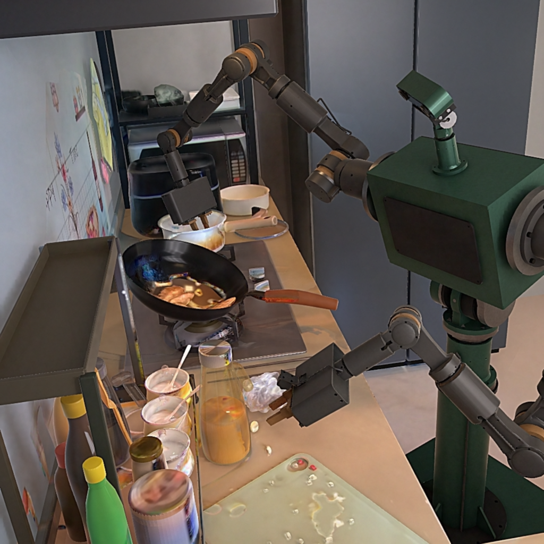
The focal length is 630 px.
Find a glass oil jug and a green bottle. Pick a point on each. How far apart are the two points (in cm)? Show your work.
Glass oil jug: pixel (214, 403), depth ≈ 102.5 cm
Green bottle: pixel (103, 500), depth ≈ 69.6 cm
Gap in the image plane ≈ 10.1 cm
Depth gap = 102.5 - 69.6 = 32.9 cm
Straight-line distance = √(gap in the image plane² + depth gap²) = √(10.1² + 32.9²) = 34.4 cm
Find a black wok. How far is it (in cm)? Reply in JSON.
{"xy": [161, 272], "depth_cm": 154.6}
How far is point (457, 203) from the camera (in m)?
1.15
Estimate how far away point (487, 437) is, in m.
1.53
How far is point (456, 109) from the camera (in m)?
2.30
